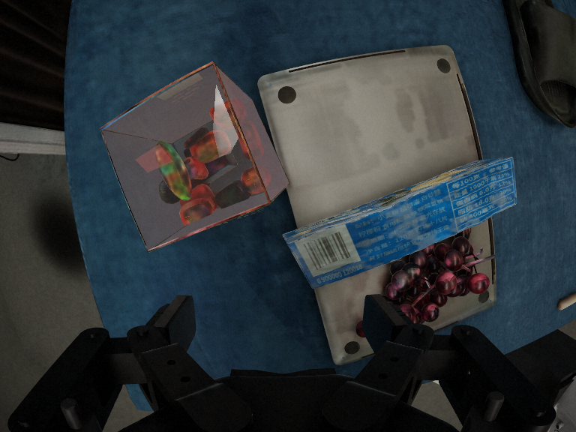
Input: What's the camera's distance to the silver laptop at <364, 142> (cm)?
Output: ~25.5 cm
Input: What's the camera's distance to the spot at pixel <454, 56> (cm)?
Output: ~24.8 cm
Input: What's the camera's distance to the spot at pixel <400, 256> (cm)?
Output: ~21.6 cm
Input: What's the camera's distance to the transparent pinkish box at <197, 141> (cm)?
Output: ~15.0 cm
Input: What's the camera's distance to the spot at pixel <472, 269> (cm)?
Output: ~25.5 cm
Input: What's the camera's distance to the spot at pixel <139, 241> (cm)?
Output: ~27.2 cm
